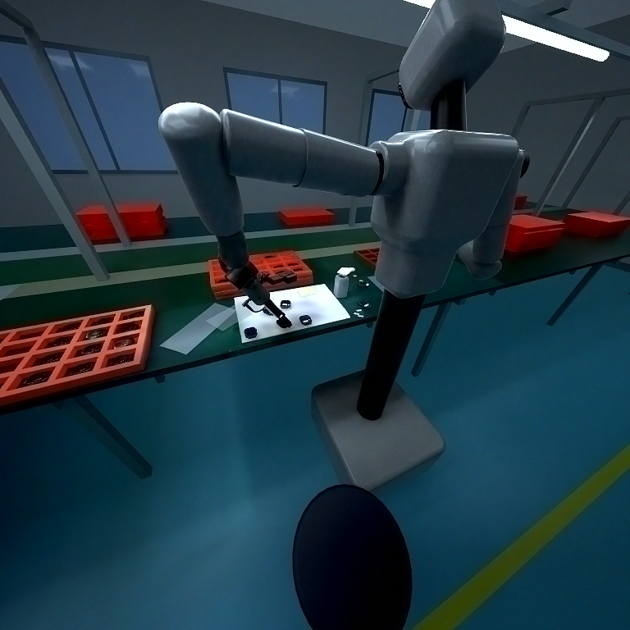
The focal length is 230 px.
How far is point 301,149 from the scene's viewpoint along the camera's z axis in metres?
0.373

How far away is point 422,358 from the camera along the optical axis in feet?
4.909

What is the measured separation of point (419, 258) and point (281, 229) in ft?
4.920

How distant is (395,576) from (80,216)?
7.491 feet

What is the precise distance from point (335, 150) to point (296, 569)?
92.6 centimetres

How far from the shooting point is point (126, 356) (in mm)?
675

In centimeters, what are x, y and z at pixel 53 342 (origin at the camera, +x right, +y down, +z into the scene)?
(-82.1, 8.6, 71.3)

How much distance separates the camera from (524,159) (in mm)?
582

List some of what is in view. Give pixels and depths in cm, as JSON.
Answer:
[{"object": "clear plastic sheet", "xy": [221, 320], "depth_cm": 85.7}, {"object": "white sheet", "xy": [318, 306], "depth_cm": 95.5}, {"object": "red tray", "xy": [20, 357], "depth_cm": 65.3}, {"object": "translucent sheet", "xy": [182, 344], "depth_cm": 75.1}]

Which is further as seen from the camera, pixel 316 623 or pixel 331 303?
pixel 331 303

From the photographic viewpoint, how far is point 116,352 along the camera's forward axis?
0.679 m

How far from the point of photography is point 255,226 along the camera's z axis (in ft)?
6.212

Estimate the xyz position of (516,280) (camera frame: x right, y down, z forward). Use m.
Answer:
(1.082, -0.187, 1.219)

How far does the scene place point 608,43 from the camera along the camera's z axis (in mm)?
854

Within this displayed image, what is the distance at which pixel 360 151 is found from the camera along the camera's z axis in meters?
0.426

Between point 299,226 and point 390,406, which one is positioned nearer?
point 390,406

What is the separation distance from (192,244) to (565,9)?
183.9 cm

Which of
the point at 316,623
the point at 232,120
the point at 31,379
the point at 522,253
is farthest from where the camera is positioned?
the point at 522,253
